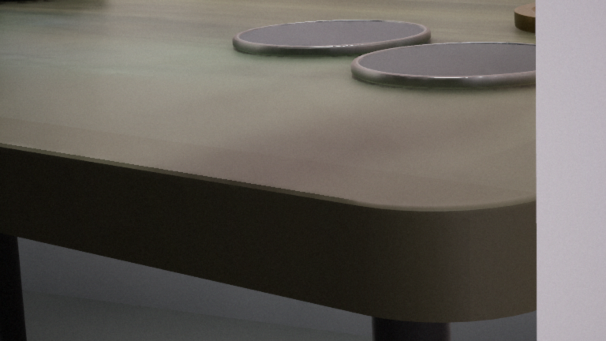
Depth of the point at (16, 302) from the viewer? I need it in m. 1.46
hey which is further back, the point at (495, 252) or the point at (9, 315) point at (9, 315)
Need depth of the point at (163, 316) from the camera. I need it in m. 2.62
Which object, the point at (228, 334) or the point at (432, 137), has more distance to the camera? point at (228, 334)
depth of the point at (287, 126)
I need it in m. 0.54
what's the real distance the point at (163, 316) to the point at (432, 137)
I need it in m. 2.15
